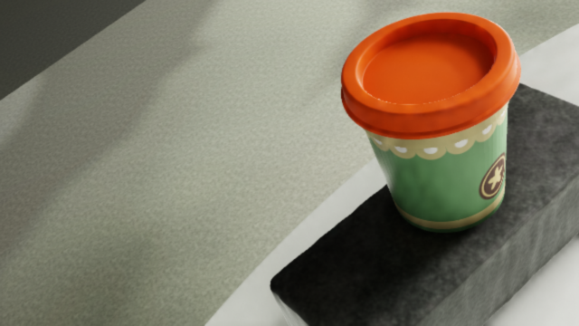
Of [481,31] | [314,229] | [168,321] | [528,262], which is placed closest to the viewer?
[481,31]

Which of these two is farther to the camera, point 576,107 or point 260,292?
point 260,292

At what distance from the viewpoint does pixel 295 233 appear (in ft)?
0.920

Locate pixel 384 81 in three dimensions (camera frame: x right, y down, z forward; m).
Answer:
(0.028, -0.024, 0.198)

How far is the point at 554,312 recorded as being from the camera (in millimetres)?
221

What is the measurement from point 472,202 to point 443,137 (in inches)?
1.31

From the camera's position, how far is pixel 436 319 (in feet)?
0.664

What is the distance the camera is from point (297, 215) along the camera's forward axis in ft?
6.003

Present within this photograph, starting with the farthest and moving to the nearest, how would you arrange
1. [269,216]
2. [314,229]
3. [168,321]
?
[269,216]
[168,321]
[314,229]

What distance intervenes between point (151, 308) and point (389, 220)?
5.238 feet

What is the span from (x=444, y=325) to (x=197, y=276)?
1.608 metres

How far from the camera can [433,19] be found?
20.7cm

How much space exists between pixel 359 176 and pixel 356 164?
5.321 ft

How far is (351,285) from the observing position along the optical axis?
21.2 centimetres

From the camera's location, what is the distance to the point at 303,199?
6.122 ft

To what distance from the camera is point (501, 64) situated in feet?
0.597

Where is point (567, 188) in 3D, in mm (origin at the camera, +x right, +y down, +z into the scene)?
(90, 8, 220)

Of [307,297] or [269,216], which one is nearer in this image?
[307,297]

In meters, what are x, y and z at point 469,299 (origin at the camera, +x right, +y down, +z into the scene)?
(0.056, 0.042, 0.210)

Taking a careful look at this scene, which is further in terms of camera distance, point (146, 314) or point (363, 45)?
point (146, 314)

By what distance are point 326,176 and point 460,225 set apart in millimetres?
1696

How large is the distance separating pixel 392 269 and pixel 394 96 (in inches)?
2.21

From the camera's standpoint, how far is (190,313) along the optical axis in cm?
168.6
